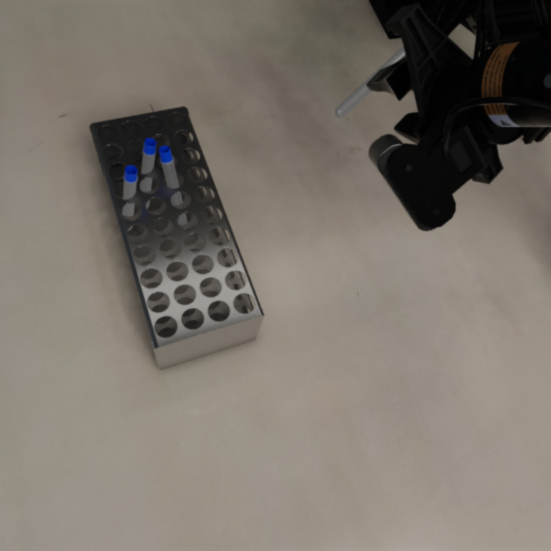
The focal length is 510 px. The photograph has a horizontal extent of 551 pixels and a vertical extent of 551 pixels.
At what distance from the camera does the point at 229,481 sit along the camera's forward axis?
51.3 cm

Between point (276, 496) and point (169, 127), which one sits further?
point (169, 127)

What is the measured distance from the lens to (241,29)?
77.4 centimetres

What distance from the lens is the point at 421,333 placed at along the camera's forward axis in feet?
2.000

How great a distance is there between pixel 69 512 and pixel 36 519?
3.0 cm

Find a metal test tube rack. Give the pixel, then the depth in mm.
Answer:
(196,326), 569 mm

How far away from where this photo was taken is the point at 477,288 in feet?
2.120

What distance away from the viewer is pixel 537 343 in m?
0.626

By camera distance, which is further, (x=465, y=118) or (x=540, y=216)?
(x=540, y=216)

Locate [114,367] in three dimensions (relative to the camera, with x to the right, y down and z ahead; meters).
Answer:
(-0.172, 0.099, 0.543)

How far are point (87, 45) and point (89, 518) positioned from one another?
612 millimetres

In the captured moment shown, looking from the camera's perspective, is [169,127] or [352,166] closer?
[169,127]

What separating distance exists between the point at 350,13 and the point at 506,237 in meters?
0.443

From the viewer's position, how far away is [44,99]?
2.202 ft

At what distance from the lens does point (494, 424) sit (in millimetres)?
576

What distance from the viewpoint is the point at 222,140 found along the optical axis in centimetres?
68.4

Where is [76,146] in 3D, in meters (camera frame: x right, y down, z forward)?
(-0.255, -0.166, 0.649)

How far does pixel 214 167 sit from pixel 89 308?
241 mm
